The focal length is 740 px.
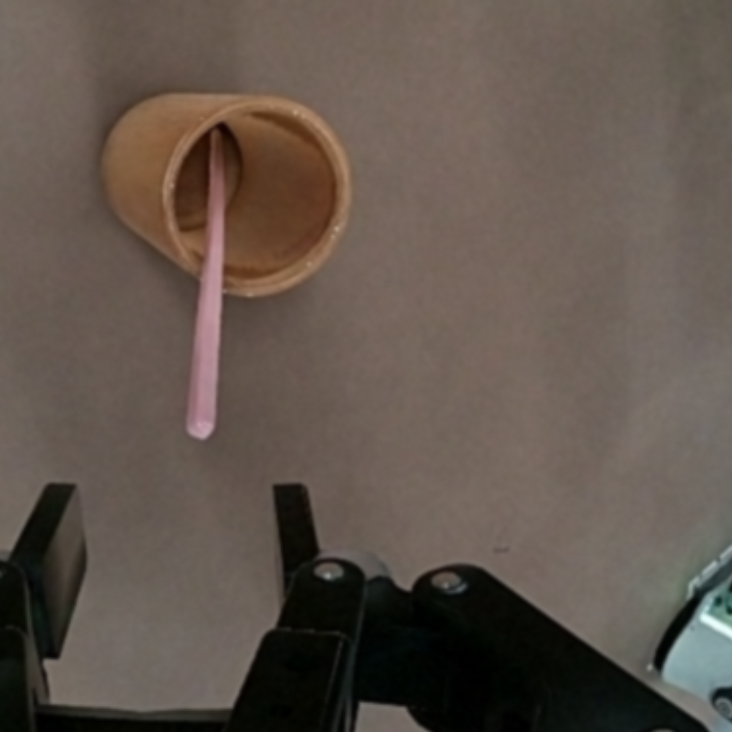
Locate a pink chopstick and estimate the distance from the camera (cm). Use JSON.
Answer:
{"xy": [197, 426], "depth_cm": 21.5}

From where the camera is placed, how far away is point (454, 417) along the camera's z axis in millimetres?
558

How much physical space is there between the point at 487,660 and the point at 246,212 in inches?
12.18

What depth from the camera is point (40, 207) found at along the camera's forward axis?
35.6cm

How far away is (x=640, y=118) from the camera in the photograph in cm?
56.4

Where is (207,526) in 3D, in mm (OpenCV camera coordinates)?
(-104, 109, 480)

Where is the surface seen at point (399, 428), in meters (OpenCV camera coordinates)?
(0.024, 0.045, 0.533)

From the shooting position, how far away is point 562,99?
1.682 feet

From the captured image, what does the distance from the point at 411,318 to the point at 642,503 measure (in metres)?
0.405

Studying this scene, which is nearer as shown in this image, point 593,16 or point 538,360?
point 593,16

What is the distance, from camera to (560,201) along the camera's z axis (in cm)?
54.3

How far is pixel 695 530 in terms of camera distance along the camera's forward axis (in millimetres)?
847

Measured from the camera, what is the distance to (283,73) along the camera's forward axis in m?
0.400

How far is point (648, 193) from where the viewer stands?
23.44 inches

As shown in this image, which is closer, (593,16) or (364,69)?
(364,69)

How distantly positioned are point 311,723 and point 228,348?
14.84 inches

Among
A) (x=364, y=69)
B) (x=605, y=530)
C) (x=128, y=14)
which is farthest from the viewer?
(x=605, y=530)

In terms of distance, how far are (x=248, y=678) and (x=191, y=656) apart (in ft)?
1.571
